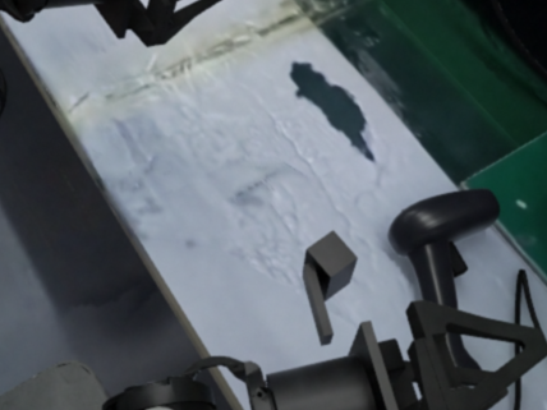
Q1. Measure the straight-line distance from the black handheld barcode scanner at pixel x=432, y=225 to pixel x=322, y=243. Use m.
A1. 0.227 m

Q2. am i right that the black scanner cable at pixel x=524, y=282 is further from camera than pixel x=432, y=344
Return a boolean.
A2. true

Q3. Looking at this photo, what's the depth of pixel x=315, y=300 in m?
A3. 0.440 m

